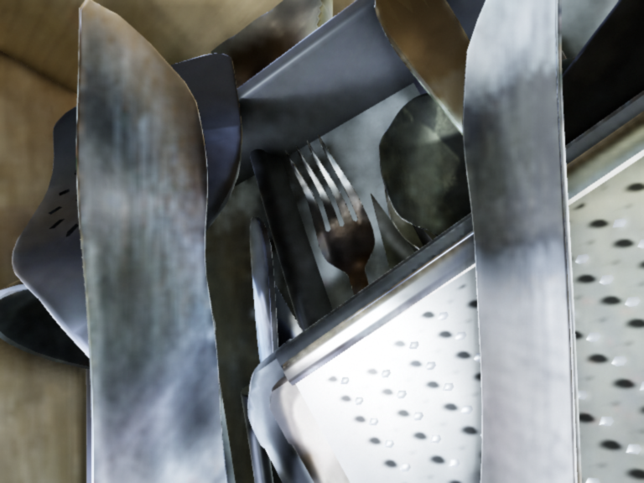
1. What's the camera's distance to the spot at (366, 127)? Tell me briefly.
About 12.4 cm.
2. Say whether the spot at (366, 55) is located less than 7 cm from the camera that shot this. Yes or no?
No.
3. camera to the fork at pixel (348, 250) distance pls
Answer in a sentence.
The fork at pixel (348, 250) sits about 11.4 cm away.
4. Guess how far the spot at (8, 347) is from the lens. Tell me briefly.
Roughly 9.7 cm from the viewpoint.
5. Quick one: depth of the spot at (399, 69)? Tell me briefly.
11.0 cm or so.
